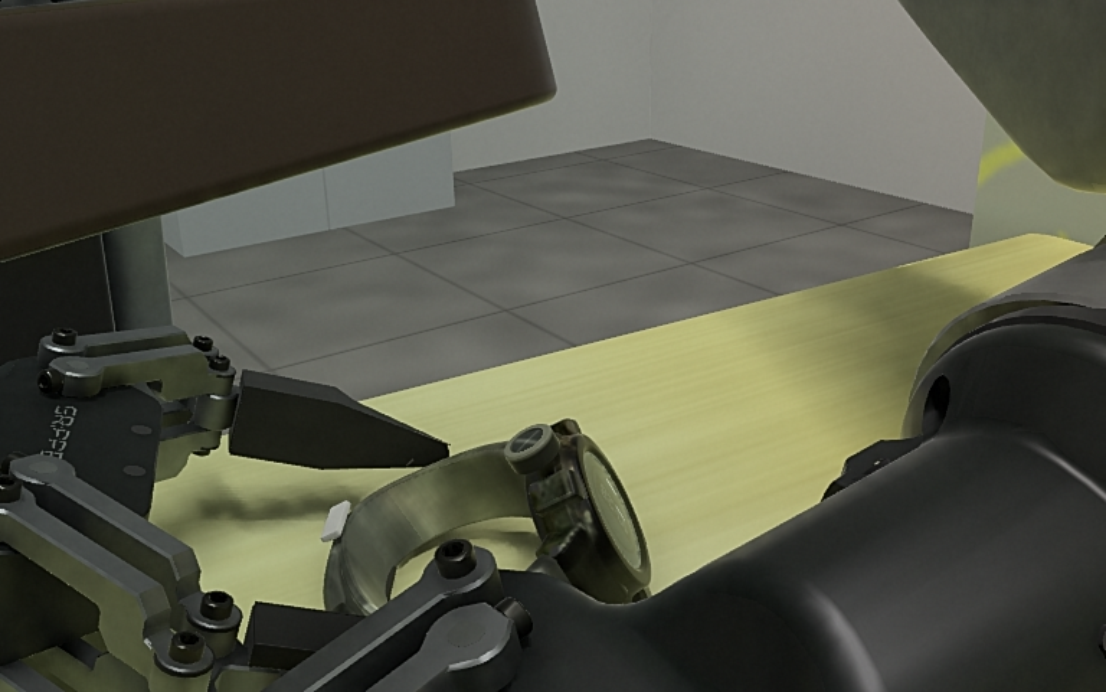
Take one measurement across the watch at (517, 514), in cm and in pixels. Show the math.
Actual size ≈ 7.6 cm
Endpoints: (325, 523), (633, 509)
Apparent size = √((633 − 325)² + (523 − 509)²) = 308 px
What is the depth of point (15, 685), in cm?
18.7
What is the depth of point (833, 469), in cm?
32.5
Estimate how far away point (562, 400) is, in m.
0.376
